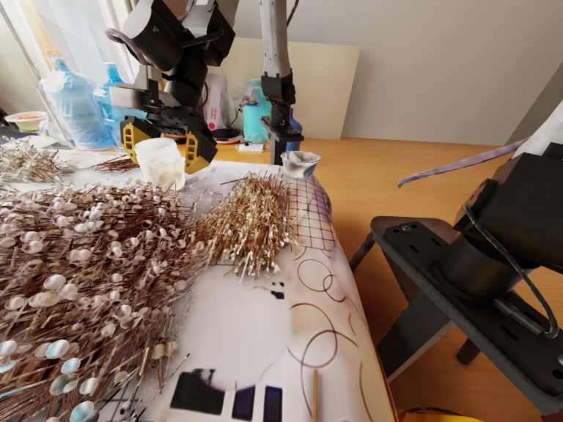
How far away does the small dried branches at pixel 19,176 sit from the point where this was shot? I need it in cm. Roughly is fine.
About 37 centimeters

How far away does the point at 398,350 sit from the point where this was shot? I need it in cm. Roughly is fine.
About 34 centimeters

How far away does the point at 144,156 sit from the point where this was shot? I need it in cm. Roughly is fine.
About 33 centimeters

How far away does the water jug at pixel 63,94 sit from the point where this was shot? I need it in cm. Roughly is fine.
About 122 centimeters

